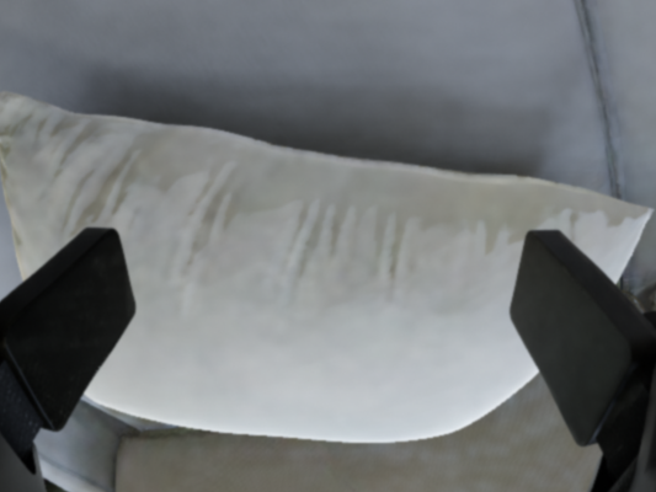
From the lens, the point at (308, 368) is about 0.21 metres away.
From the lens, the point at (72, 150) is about 0.18 metres away.
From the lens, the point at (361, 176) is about 0.22 metres away.
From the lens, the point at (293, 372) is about 0.21 metres away.
